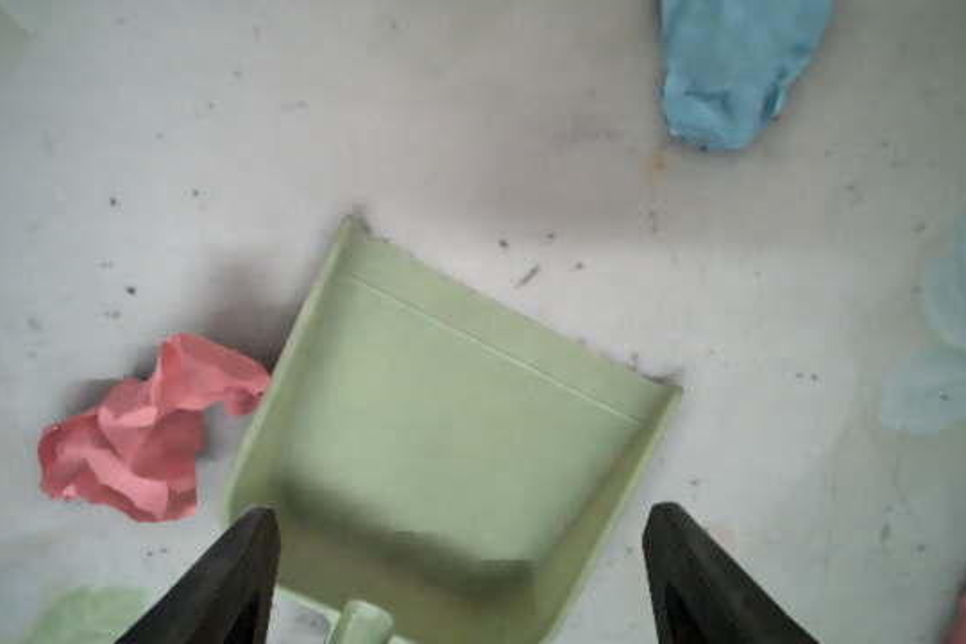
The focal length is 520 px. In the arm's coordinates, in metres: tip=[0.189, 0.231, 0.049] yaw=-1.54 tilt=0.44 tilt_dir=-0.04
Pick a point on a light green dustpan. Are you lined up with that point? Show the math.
Light green dustpan: pixel (498, 451)
Spot straight below the gripper: (455, 404)
Offset right in the image ~ 0.015 m
Offset up in the image ~ -0.017 m
Image right, in the arm's axes = (cos(yaw), sin(yaw)) = (cos(-1.54), sin(-1.54)) = (0.031, -1.000)
Image up, in the arm's axes = (-sin(yaw), cos(yaw)) = (1.000, 0.031)
Move = offset right * image right + offset up * image up = 0.015 * (0.031, -1.000) + (-0.017) * (1.000, 0.031) = (-0.017, -0.016) m
Target = tip + move = (0.189, 0.231) + (-0.017, -0.016) = (0.172, 0.215) m
Distance to move = sqrt((-0.017)**2 + (-0.016)**2) = 0.023 m
Lined up (within 0.02 m)? 0.023 >= 0.02, so no
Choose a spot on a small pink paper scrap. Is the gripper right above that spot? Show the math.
Small pink paper scrap: pixel (99, 466)
Spot straight below the gripper: (455, 404)
Offset right in the image ~ -0.111 m
Offset up in the image ~ -0.015 m
Image right, in the arm's axes = (cos(yaw), sin(yaw)) = (cos(-1.54), sin(-1.54)) = (0.031, -1.000)
Image up, in the arm's axes = (-sin(yaw), cos(yaw)) = (1.000, 0.031)
Move = offset right * image right + offset up * image up = -0.111 * (0.031, -1.000) + (-0.015) * (1.000, 0.031) = (-0.018, 0.111) m
Target = tip + move = (0.189, 0.231) + (-0.018, 0.111) = (0.171, 0.342) m
Distance to move = sqrt((-0.018)**2 + 0.111**2) = 0.112 m
Lined up (within 0.02 m)? 0.112 >= 0.02, so no
